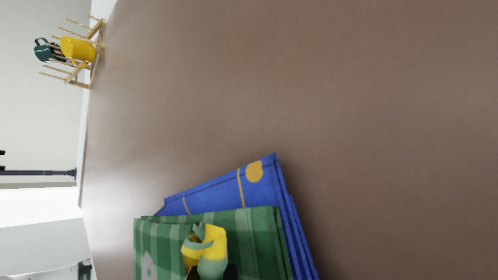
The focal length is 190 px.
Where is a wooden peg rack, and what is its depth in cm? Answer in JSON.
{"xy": [102, 21], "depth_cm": 67.1}
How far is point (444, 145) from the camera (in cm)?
7.8
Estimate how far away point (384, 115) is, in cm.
9.2
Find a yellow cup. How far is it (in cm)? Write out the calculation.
Pixel: (87, 52)
Edge pixels: (74, 65), (79, 38)
Apparent size = √((79 − 74)² + (65 − 38)²) = 27 px
Actual size ≈ 9.0 cm
Distance from the camera = focal length × actual size ÷ apparent size = 190 × 9.0 ÷ 27 = 63.3 cm
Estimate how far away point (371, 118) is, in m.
0.096
